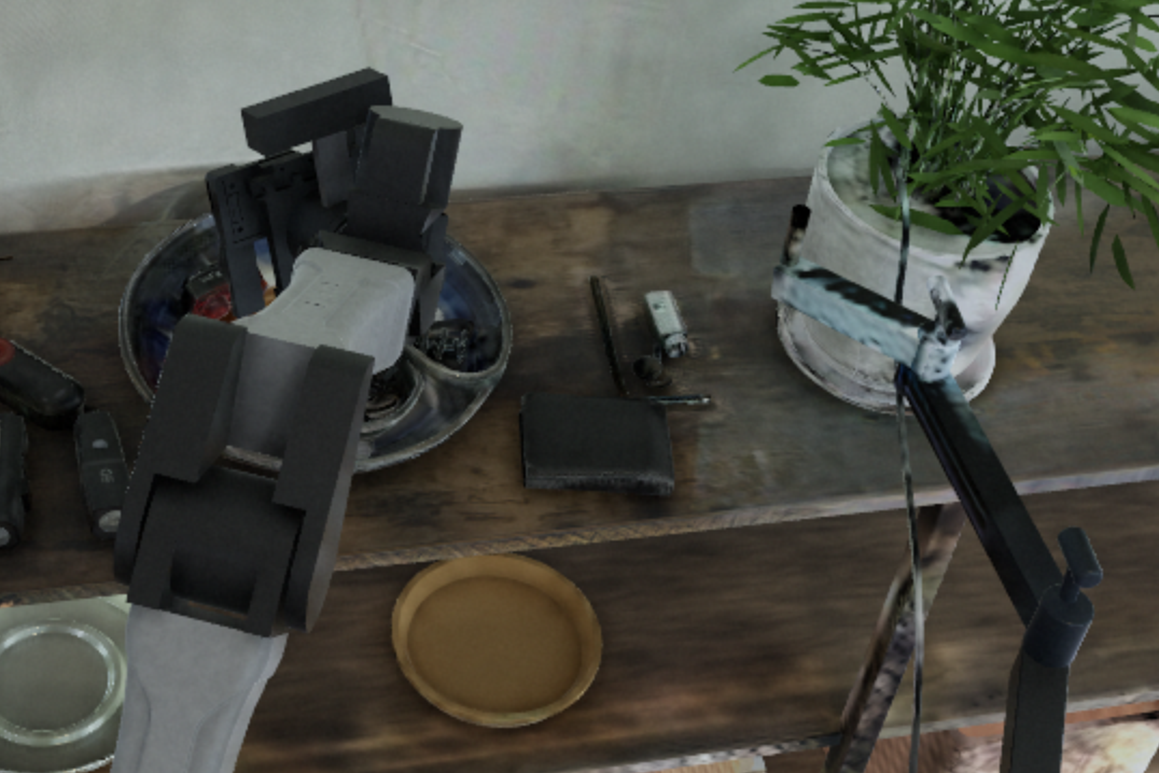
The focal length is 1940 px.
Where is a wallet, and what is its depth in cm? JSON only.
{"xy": [578, 442], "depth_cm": 135.9}
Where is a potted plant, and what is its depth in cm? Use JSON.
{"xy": [1007, 225], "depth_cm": 137.4}
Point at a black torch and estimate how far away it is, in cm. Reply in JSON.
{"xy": [102, 431], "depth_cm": 131.6}
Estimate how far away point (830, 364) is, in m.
1.461
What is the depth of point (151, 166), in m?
1.514
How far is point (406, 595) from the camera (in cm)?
166.4
